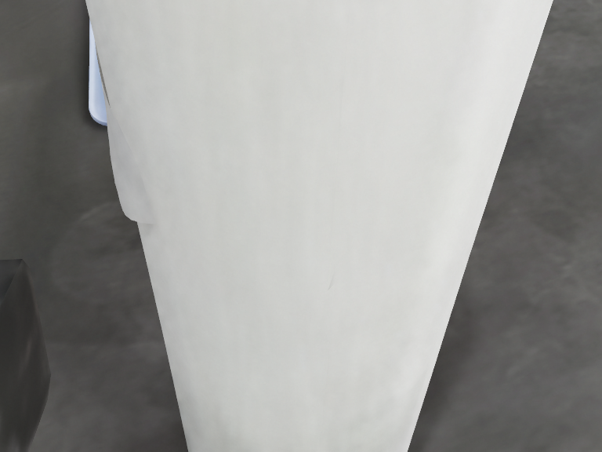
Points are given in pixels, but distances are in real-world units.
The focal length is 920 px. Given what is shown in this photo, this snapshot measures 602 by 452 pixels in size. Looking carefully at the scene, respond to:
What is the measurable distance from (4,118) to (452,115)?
10.08 inches

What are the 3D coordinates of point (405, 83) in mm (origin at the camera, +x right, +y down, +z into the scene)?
(10, -13, 85)

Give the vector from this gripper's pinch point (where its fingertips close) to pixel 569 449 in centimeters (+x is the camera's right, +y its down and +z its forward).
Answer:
(6.8, 5.4, 12.4)

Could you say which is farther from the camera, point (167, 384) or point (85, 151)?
point (85, 151)

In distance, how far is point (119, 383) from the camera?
0.260 metres

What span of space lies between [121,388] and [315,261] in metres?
0.166

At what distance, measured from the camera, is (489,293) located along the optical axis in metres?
0.277

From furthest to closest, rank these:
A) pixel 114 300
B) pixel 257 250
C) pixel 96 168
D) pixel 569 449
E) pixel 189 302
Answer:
pixel 96 168 → pixel 114 300 → pixel 569 449 → pixel 189 302 → pixel 257 250

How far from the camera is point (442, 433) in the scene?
9.88 inches

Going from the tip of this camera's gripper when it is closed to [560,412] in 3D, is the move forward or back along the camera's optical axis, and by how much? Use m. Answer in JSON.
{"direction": "forward", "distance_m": 0.130}

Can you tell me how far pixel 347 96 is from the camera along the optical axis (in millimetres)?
84

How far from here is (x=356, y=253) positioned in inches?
4.22

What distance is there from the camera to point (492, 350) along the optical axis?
0.871ft

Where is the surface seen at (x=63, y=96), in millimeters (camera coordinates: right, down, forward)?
(-84, -45, 324)

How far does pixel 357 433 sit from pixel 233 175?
7.3 cm

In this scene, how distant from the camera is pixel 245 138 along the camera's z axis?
9.1 cm

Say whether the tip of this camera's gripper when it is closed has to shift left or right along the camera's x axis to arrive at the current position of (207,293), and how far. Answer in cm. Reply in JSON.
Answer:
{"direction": "left", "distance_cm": 1.8}

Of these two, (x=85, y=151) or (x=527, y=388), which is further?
(x=85, y=151)

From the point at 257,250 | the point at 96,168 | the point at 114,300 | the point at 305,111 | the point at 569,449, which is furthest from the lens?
the point at 96,168

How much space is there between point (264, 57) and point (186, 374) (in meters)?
0.085

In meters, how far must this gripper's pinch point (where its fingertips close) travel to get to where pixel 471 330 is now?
0.153

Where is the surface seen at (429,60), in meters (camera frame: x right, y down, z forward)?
(0.012, -0.015, 0.084)

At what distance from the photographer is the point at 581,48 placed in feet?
1.107

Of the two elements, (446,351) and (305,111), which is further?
(446,351)

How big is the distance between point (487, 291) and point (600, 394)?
0.044 m

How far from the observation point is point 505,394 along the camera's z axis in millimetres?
258

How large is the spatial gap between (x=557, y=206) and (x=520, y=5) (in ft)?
0.721
